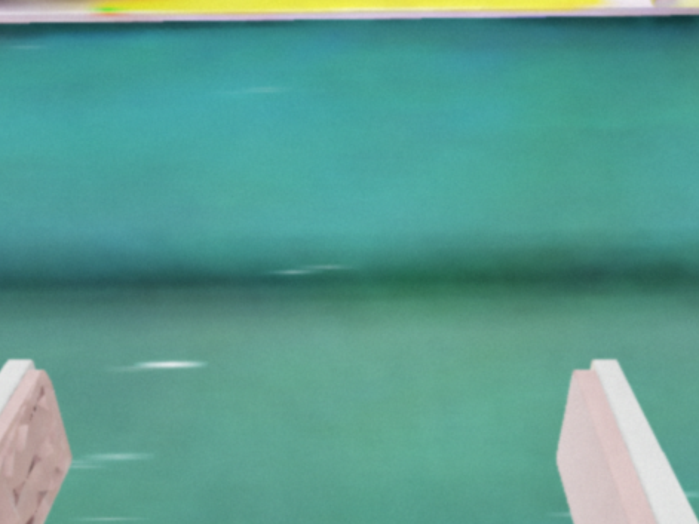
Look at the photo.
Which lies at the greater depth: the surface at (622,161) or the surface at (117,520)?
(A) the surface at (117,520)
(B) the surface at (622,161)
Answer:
B
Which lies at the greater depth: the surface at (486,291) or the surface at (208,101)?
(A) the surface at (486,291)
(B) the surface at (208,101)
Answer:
B
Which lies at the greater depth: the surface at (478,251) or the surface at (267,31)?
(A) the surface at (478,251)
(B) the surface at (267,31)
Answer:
B
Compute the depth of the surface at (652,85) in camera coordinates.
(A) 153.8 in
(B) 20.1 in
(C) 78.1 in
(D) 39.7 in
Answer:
B
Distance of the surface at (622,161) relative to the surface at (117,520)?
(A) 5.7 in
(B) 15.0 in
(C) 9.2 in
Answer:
B
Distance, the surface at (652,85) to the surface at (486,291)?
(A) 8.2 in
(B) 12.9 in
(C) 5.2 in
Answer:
A
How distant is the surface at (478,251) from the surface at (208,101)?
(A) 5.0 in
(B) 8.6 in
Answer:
B
